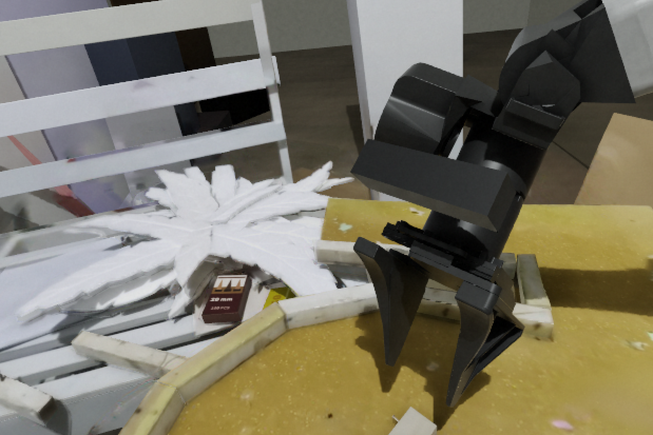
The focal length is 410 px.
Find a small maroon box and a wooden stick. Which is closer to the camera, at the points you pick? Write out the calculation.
Small maroon box: pixel (231, 293), depth ≈ 68.7 cm
Wooden stick: pixel (121, 356), depth ≈ 59.3 cm
Compare the depths: 59.3 < 68.7
Answer: wooden stick
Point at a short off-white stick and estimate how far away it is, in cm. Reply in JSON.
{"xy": [43, 402], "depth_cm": 54.6}
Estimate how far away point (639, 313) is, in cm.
46.5
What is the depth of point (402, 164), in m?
0.24
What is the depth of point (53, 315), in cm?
72.1
